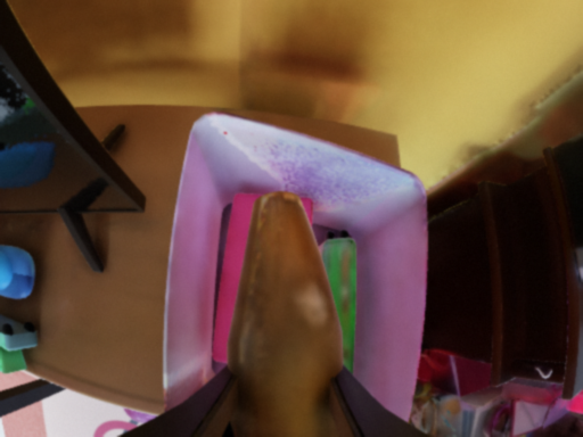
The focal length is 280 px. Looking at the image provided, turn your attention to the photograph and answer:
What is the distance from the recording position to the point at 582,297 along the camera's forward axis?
8.39 inches

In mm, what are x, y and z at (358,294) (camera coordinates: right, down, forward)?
(55, 63, 220)

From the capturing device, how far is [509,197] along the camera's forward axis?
1.289ft

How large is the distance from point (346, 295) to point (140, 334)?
0.558 ft

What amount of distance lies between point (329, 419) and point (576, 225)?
0.40 meters

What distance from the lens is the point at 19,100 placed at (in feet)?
0.21

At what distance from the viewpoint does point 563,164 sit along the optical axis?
0.825 ft

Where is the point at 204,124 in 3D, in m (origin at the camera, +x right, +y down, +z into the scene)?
(-0.049, -0.053, 0.144)

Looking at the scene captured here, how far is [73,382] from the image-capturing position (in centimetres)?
16.6

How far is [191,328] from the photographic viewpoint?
0.15 meters

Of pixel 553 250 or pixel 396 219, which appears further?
pixel 553 250

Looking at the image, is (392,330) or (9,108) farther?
(392,330)

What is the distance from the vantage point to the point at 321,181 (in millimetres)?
183

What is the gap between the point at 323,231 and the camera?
9.41 inches

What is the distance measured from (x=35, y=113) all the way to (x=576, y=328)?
52.7 cm

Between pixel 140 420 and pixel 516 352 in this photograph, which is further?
pixel 516 352
